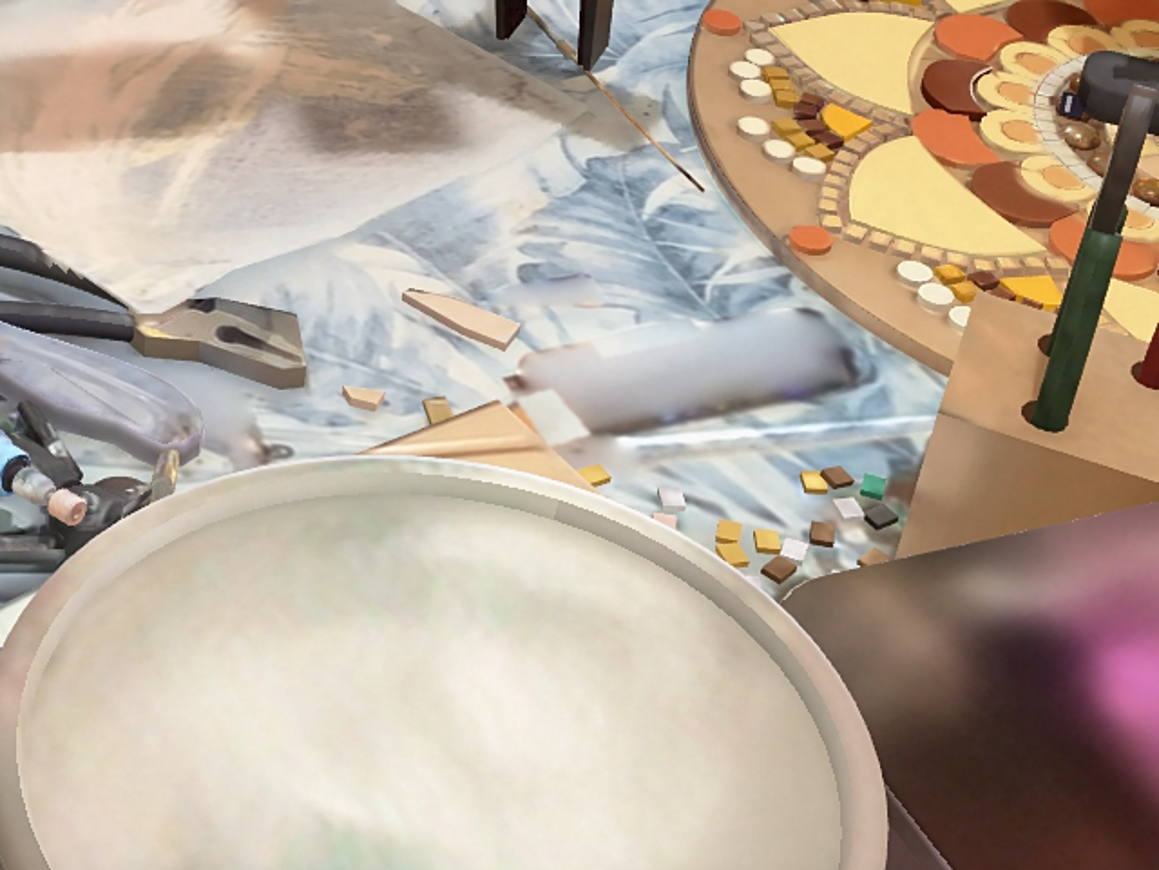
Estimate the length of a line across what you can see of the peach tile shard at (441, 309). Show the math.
Actual size ≈ 5.1 cm
Edge pixels: (402, 293), (513, 338)
Apparent size = √((513 − 402)² + (338 − 293)²) = 120 px
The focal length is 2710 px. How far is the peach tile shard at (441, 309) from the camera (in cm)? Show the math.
Distance from the camera = focal length × actual size ÷ apparent size = 2710 × 5.1 ÷ 120 = 115.2 cm
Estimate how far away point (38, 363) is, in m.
1.002
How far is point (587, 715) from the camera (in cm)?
71.0
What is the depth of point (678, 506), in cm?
100.9
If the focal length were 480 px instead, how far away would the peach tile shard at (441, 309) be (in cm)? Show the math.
Distance from the camera = focal length × actual size ÷ apparent size = 480 × 5.1 ÷ 120 = 20.4 cm
